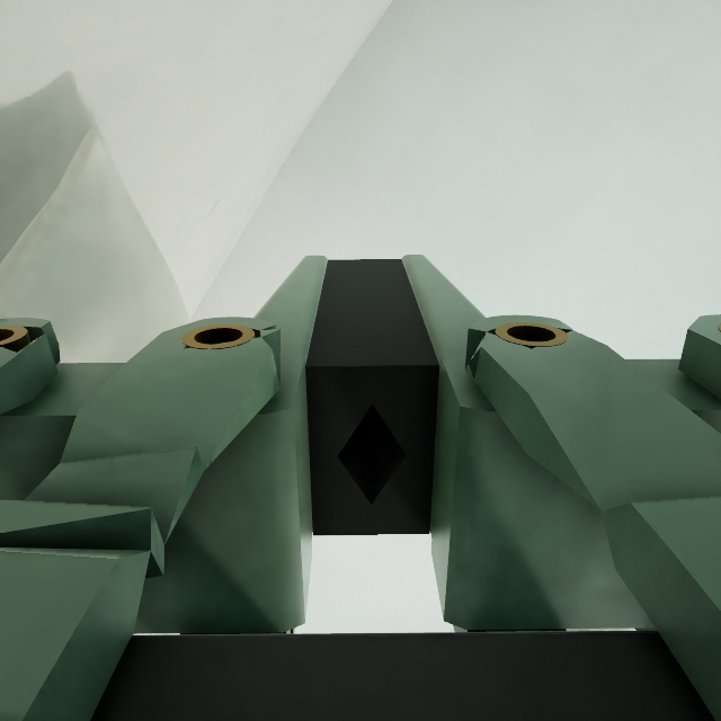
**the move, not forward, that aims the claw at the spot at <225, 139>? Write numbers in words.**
one hundred seven millimetres to the left, twenty-six millimetres up

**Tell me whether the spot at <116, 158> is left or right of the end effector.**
left

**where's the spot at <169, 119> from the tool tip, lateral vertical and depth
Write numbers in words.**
one hundred eighteen millimetres to the left, thirty-eight millimetres up, two hundred eighty millimetres forward

